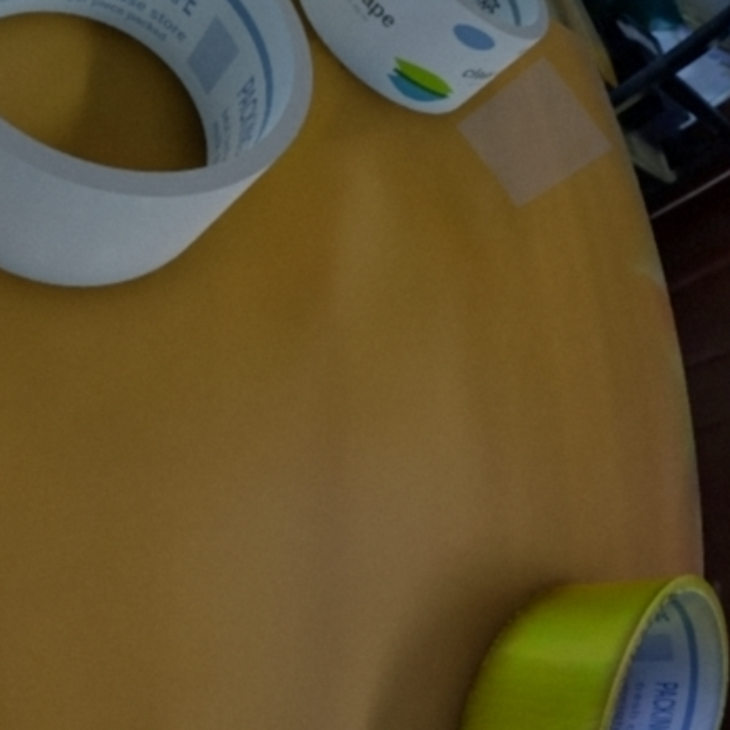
Would the yellow tape roll at <608, 689> be more than 0.073 m from the camera in this shot? Write 1 for yes and 0 for no.

1

Depth of the surface at <92, 99> from the viewer?

0.136 m

Estimate depth: the surface at <533, 515>.

0.200 m

Is the surface at <572, 498> nearer than 0.3 m to the camera or not? Write 1 for yes and 0 for no.

1

the camera and the surface at <211, 30> more than 0.3 m apart? Write 1 for yes and 0 for no.

0

